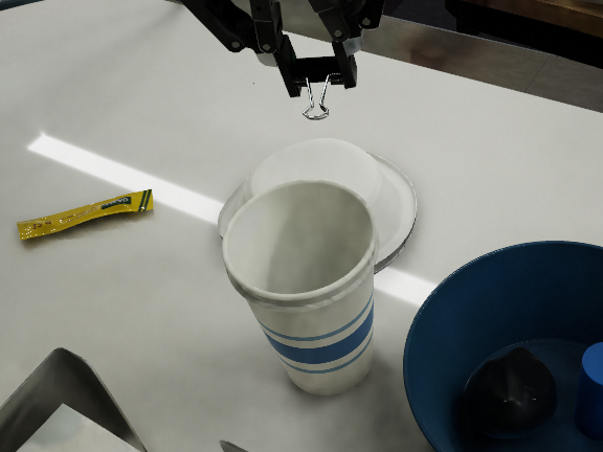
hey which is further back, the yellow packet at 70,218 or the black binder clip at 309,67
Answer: The yellow packet, by depth.
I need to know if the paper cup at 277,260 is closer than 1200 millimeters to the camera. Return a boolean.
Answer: true
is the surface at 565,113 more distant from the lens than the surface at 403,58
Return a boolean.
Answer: false
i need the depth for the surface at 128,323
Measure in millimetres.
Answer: Estimated at 605 millimeters.
